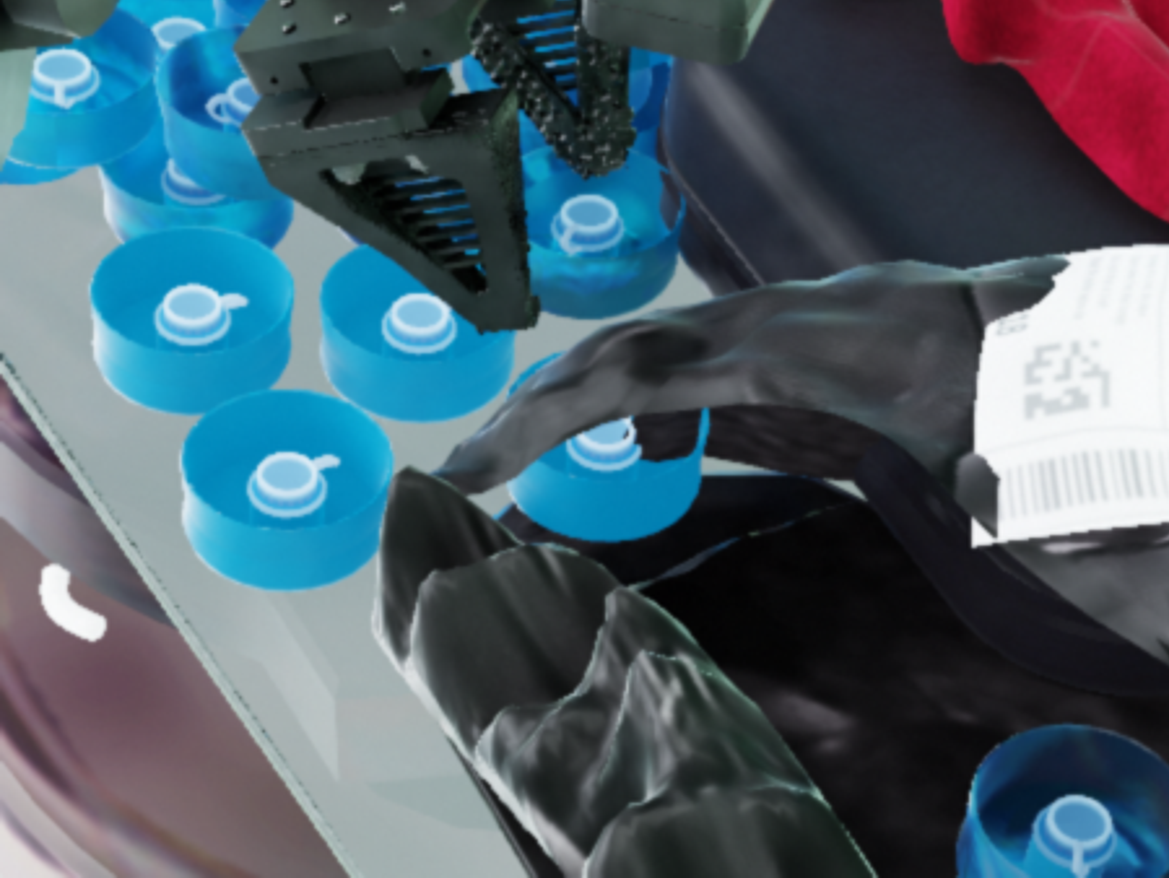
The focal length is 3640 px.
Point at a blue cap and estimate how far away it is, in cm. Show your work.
Position in the image: (183, 315)
Endpoints: (93, 320), (290, 320)
Size in pixels = 290 − 93 = 197 px
True size ≈ 5.4 cm
Depth = focal length × true size ÷ size in pixels = 3640 × 5.4 ÷ 197 = 99.8 cm
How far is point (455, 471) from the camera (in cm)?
95.3
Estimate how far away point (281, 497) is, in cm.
97.8
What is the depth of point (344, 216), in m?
0.924
